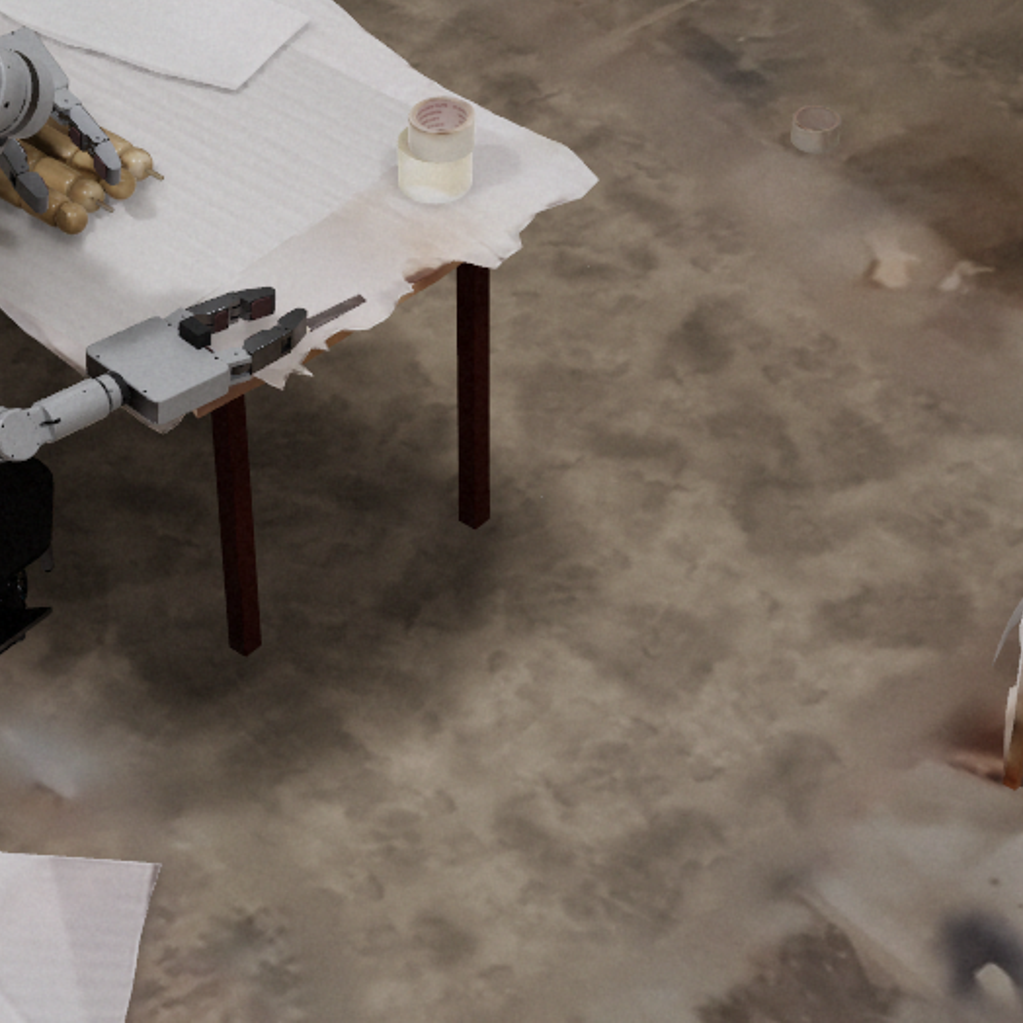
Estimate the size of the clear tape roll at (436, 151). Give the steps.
Actual size ≈ 9.5 cm
Opposite edges: (408, 128), (476, 128)
Size in the image = 476 − 408 = 68 px
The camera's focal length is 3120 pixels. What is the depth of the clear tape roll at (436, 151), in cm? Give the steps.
Distance from the camera = focal length × actual size / size in the image = 3120 × 9.5 / 68 = 435.9 cm
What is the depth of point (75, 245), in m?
4.36
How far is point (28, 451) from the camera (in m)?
3.92
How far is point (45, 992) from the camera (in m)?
4.23
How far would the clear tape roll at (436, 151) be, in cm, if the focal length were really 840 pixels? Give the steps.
Distance from the camera = focal length × actual size / size in the image = 840 × 9.5 / 68 = 117.4 cm
